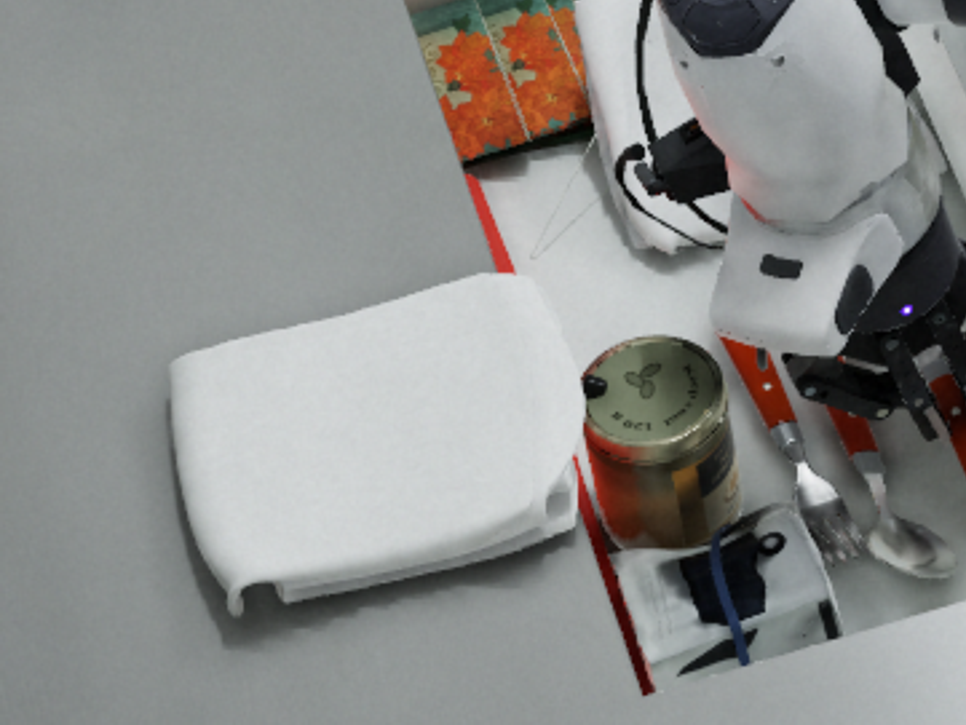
**Question:** What is the width of the white folded cloth at x=325, y=480, in meters? Leave out the unit.
**Answer:** 0.18

